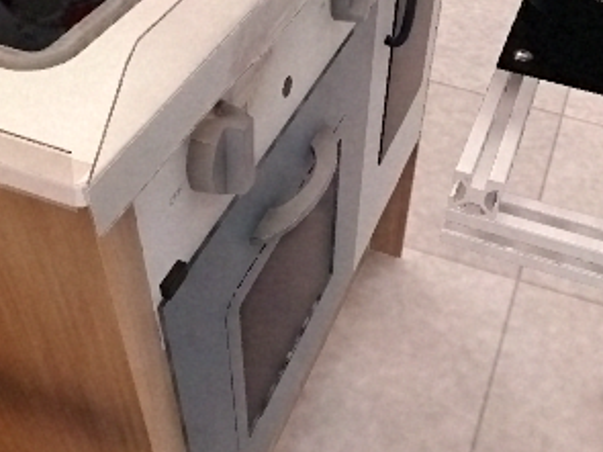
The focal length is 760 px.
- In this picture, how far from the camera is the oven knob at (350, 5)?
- About 48.2 cm
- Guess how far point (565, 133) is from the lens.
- About 139.7 cm
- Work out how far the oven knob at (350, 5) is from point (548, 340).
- About 72.5 cm
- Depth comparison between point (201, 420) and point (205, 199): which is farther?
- Point (201, 420)
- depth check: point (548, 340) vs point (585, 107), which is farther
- Point (585, 107)
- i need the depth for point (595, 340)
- About 105.5 cm
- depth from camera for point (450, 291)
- About 111.9 cm
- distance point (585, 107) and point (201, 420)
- About 122.6 cm
